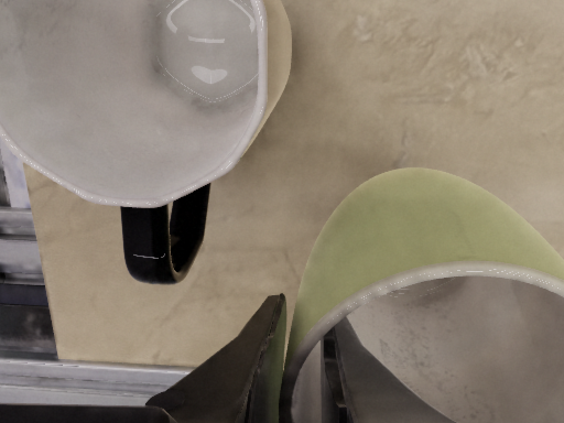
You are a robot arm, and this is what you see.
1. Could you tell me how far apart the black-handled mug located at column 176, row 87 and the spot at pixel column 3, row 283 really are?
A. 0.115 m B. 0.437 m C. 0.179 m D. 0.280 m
C. 0.179 m
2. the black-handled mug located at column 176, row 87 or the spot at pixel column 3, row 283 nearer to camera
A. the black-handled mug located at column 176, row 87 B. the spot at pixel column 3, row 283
A. the black-handled mug located at column 176, row 87
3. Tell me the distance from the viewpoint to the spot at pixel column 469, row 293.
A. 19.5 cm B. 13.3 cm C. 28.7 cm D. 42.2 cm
A. 19.5 cm
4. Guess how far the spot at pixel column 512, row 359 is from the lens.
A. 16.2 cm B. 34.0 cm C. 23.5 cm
A. 16.2 cm
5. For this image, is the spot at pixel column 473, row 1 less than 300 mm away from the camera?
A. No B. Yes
B. Yes
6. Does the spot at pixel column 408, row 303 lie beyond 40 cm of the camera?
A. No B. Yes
A. No
